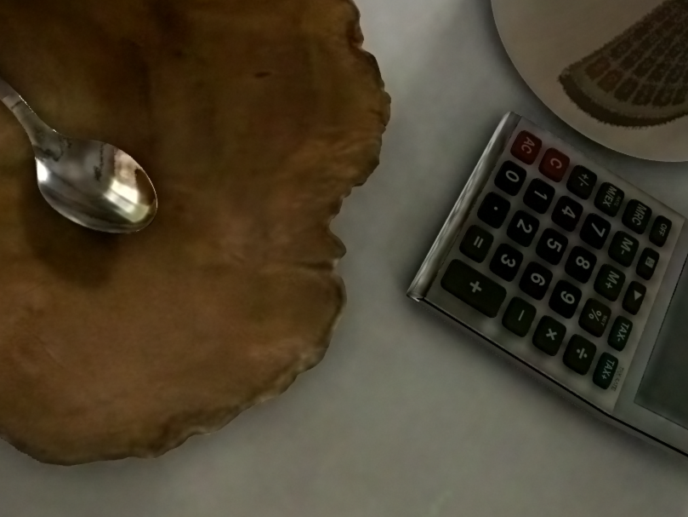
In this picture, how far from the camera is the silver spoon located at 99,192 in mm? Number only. 268
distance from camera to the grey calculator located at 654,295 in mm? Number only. 324
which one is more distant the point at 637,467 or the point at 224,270 point at 637,467
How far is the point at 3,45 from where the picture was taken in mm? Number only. 280
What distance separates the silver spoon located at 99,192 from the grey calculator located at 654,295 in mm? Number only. 226
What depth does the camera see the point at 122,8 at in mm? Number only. 287
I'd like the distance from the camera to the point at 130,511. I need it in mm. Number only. 249
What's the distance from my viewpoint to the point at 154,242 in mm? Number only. 263
